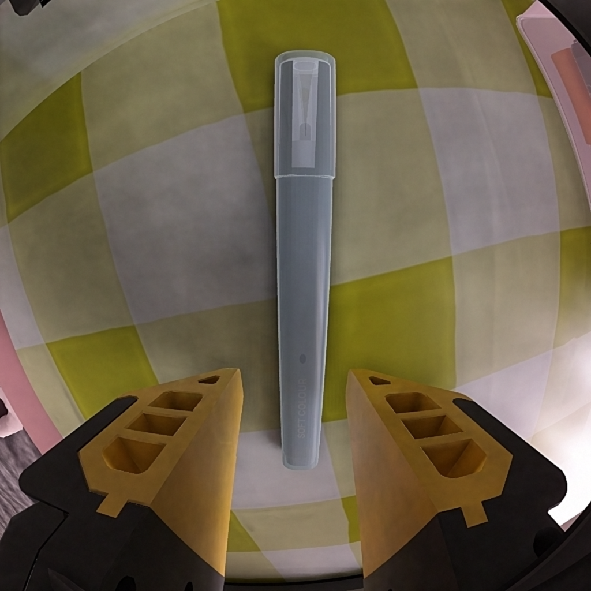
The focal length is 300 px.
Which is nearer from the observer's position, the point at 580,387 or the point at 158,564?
the point at 158,564

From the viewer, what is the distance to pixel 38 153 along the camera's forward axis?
0.08 metres

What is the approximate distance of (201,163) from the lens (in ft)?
0.28

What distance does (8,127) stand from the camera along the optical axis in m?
0.05

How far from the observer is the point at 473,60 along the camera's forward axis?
0.07 meters

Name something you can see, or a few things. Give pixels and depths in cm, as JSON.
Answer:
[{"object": "grey-blue highlighter", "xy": [301, 414], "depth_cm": 9.5}]

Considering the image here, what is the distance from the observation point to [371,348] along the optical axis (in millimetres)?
100

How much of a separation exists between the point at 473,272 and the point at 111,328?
133mm

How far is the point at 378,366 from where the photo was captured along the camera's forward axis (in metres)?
0.10

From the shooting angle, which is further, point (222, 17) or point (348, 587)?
point (348, 587)

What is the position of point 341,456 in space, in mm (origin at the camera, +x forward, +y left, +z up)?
(115, -20, -68)

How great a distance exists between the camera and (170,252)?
0.09 metres

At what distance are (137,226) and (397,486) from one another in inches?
3.98

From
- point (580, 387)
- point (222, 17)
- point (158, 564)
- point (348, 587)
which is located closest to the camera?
point (158, 564)

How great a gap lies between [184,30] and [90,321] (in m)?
0.11

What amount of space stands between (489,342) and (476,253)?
0.04 metres

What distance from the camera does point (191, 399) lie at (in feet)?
0.24

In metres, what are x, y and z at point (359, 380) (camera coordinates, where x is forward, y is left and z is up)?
(0.079, -0.017, -0.023)
